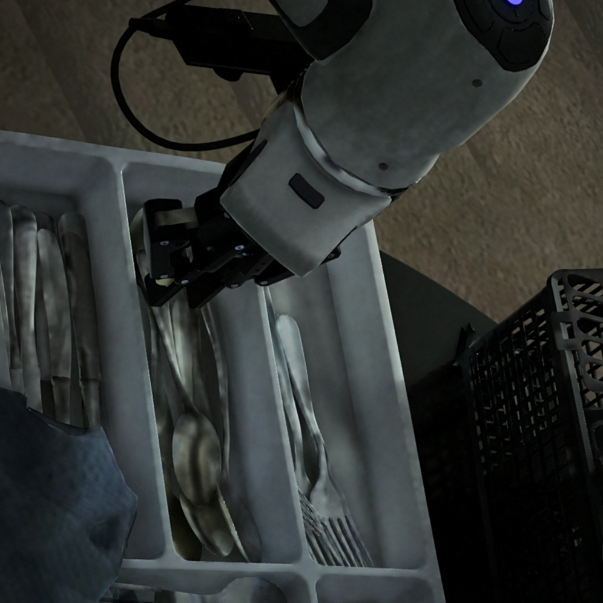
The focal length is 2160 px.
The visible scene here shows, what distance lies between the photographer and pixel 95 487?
1226 mm

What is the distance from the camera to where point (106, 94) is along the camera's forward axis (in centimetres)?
241.6

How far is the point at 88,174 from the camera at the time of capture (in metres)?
1.371

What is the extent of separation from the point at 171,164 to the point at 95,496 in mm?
259

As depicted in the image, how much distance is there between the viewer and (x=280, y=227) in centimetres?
115.2

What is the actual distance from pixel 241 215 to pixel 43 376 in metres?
0.219

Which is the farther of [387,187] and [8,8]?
[8,8]

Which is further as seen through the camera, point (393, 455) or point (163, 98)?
point (163, 98)

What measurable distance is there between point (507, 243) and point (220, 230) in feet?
4.628

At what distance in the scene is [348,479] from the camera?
1402mm

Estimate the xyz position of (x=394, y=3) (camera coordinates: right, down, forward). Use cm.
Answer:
(4.7, -15.2, 110.1)

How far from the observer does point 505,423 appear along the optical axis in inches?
58.16

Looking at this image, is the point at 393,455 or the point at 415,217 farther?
the point at 415,217

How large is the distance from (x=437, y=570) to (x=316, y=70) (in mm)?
356

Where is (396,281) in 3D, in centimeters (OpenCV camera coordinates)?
(6.7, -1.4, 150.7)

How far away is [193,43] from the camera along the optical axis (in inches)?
47.58

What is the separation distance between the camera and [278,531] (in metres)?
1.325
